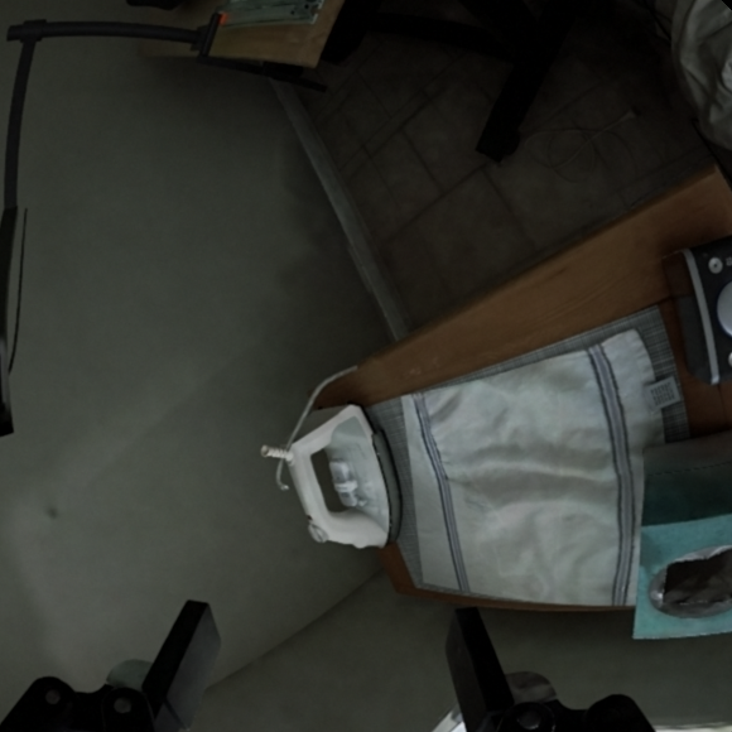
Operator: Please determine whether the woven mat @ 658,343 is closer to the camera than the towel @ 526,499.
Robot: yes
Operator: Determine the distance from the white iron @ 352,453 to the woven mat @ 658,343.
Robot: Approximately 39.3 cm.
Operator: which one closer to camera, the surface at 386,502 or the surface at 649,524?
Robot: Should be the surface at 649,524.
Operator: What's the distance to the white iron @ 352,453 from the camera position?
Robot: That's 48.7 cm.
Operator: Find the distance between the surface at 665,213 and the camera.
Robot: Estimated at 21.1 cm.
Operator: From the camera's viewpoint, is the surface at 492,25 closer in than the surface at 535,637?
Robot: no
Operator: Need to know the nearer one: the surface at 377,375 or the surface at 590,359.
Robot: Looks like the surface at 590,359.
